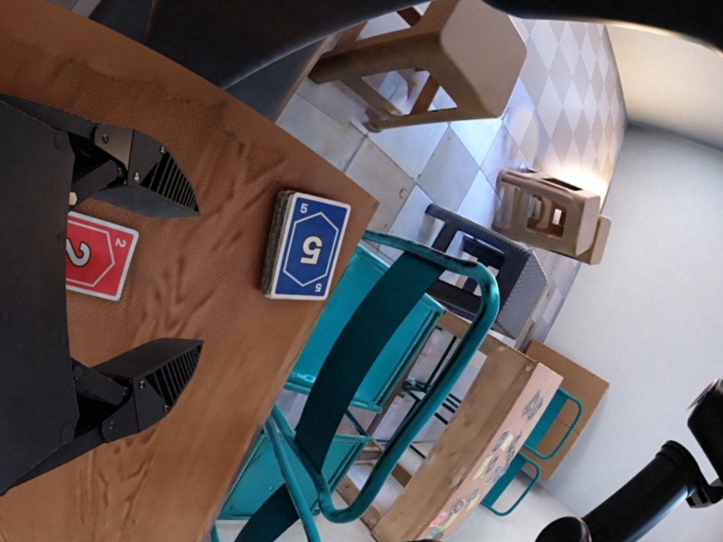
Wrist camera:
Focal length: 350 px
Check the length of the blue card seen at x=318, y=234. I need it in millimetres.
83mm
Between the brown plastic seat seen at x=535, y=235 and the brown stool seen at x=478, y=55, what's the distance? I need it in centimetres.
112.1cm
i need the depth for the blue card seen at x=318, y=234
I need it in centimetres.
26.8cm
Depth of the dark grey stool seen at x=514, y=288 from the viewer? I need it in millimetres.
1030mm
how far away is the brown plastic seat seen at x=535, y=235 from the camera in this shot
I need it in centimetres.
144.7cm
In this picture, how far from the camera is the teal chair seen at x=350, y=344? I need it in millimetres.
483mm
